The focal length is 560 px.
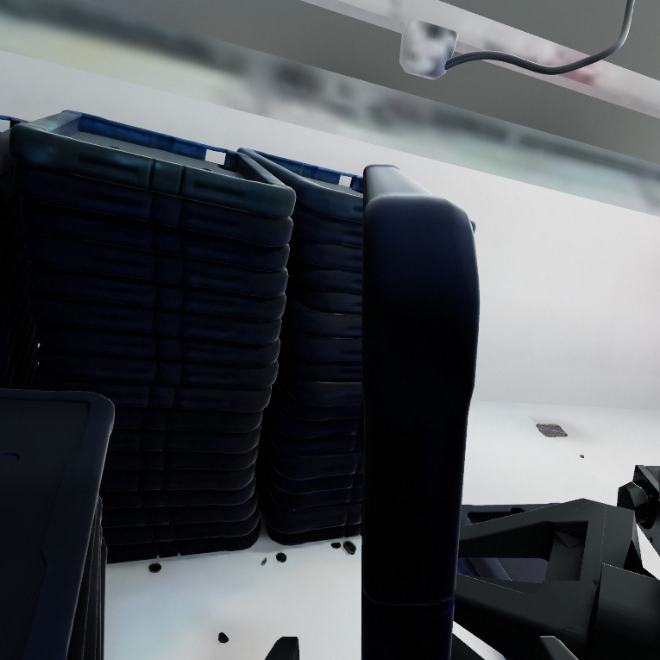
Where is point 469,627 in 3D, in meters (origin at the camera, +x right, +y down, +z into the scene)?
(0.043, 0.090, 0.167)

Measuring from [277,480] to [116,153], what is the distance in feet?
0.91

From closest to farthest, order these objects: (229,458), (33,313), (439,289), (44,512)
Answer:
(439,289), (44,512), (33,313), (229,458)

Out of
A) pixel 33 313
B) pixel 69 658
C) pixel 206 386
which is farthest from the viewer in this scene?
pixel 206 386

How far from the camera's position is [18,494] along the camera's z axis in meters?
0.25

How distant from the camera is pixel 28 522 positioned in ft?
0.78

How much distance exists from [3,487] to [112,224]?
13.9 cm

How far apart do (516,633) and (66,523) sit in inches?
7.19

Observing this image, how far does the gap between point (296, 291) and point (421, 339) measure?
33.9 cm

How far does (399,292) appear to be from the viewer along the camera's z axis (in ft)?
0.25

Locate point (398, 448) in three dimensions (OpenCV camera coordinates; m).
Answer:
(0.010, 0.018, 0.084)

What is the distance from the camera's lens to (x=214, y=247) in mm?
330

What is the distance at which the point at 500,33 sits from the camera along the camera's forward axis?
388 millimetres

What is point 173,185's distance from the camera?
0.30m

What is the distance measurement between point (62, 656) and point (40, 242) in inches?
8.04

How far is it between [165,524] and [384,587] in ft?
1.21

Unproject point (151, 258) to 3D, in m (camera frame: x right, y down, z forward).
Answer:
(-0.101, -0.041, 0.324)

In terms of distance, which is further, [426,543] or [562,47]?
[562,47]

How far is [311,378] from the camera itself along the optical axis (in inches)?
16.24

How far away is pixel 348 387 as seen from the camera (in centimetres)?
42.3

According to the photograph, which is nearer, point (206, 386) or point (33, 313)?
point (33, 313)

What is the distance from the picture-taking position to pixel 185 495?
1.359 ft

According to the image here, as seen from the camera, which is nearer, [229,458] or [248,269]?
[248,269]
